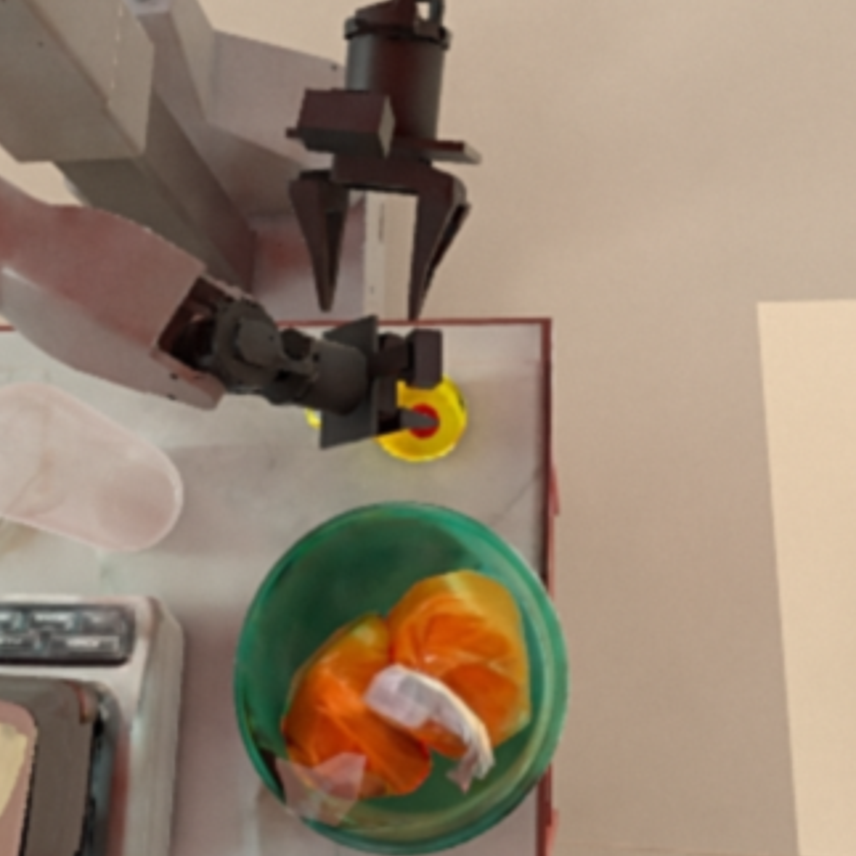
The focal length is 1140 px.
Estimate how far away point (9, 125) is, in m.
1.298
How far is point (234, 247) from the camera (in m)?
1.797
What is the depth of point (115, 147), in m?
1.343
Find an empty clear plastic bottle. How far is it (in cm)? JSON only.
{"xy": [120, 507], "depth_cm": 92.1}
